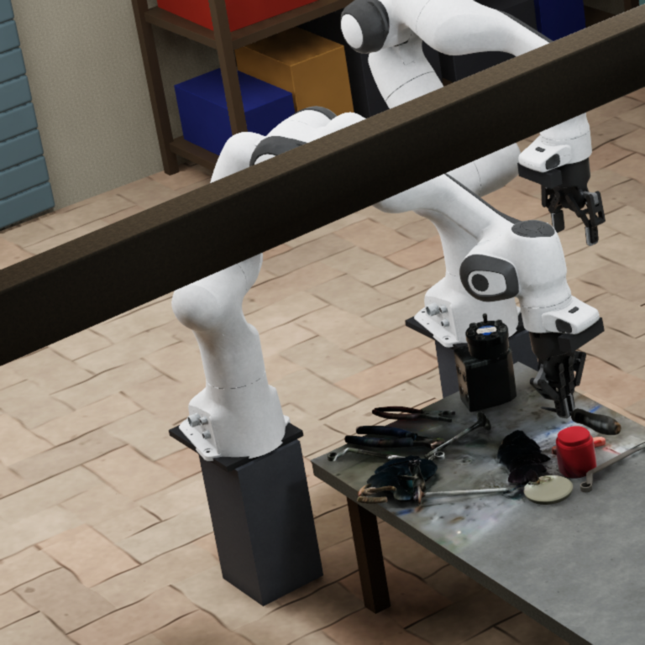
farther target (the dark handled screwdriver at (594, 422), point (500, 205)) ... point (500, 205)
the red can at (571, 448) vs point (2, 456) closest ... the red can at (571, 448)
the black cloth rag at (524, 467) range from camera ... 432 centimeters
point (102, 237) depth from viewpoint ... 260 centimeters
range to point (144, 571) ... 480 centimeters
